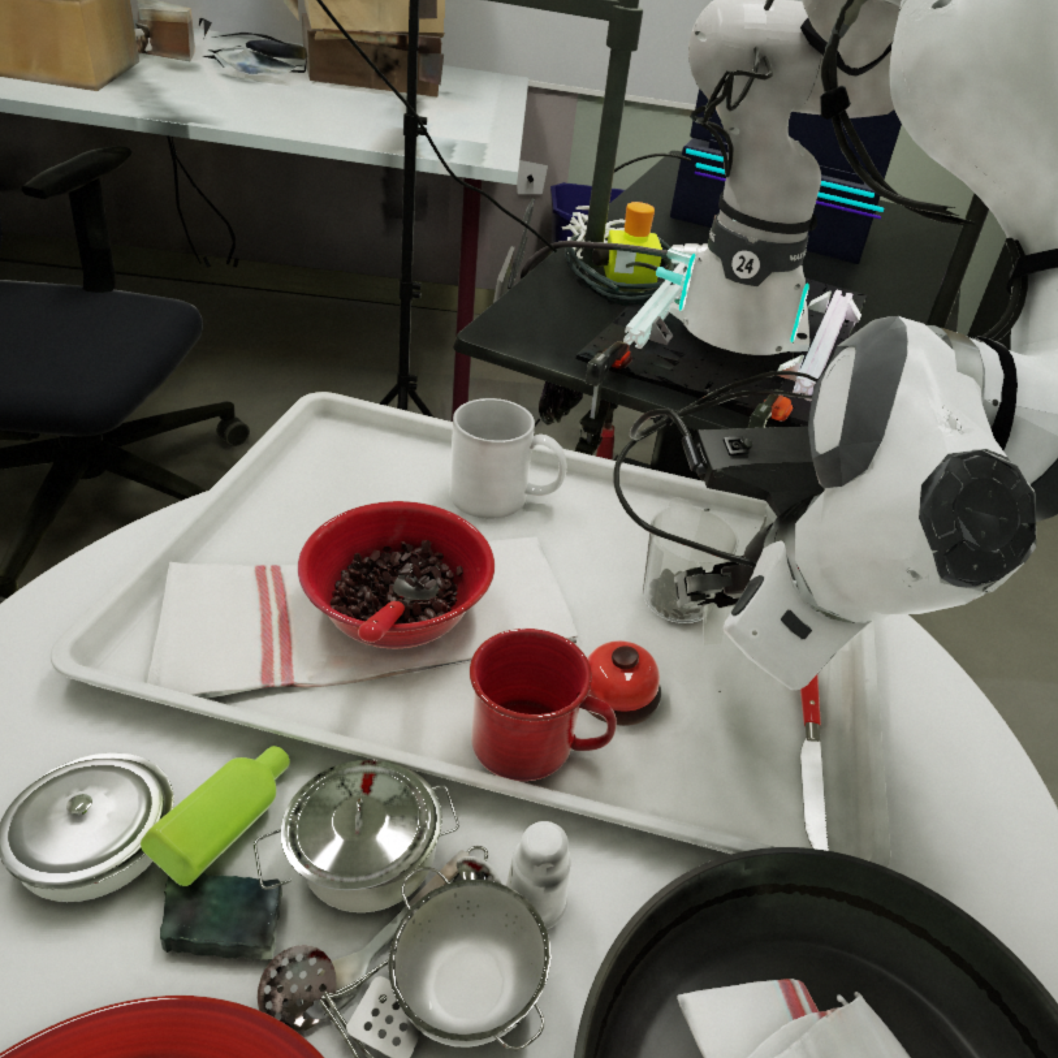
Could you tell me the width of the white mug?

115 mm

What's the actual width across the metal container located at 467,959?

96 mm

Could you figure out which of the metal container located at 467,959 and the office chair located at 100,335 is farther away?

The office chair

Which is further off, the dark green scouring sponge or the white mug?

The white mug

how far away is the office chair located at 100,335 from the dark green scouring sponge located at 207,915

1499 mm

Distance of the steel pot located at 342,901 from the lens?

600 mm

